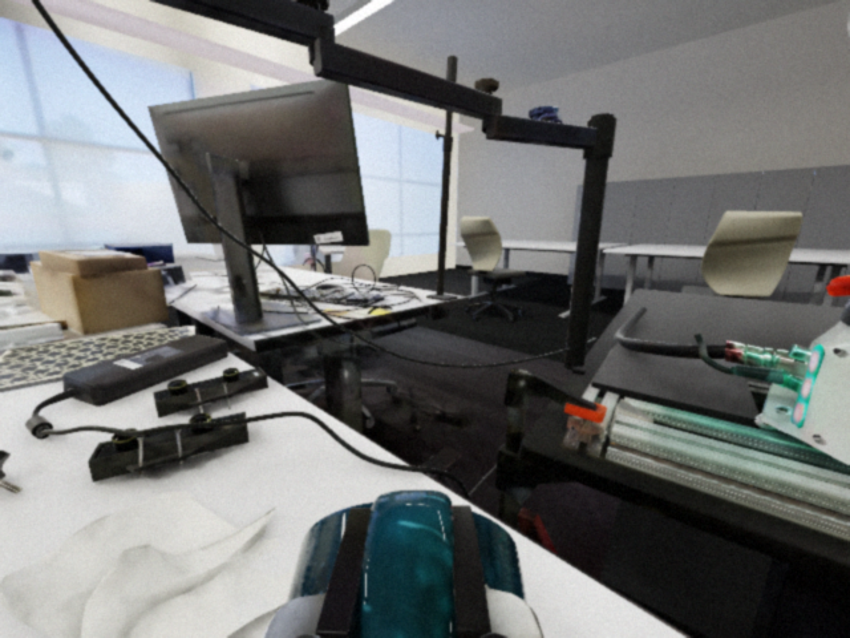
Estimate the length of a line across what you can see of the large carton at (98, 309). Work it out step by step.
True span: about 13.0 cm
Opposite edges: (97, 332), (100, 273)
Span in the image = sqrt((100 - 97)^2 + (332 - 273)^2) = 59 px
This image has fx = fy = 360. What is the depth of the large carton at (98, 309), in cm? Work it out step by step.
Depth = focal length * true span / span in the image = 360 * 13.0 / 59 = 79.3 cm
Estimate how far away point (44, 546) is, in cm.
27.1
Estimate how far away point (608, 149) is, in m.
0.51
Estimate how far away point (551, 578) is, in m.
0.25
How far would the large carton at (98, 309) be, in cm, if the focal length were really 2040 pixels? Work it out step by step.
Depth = focal length * true span / span in the image = 2040 * 13.0 / 59 = 449.5 cm
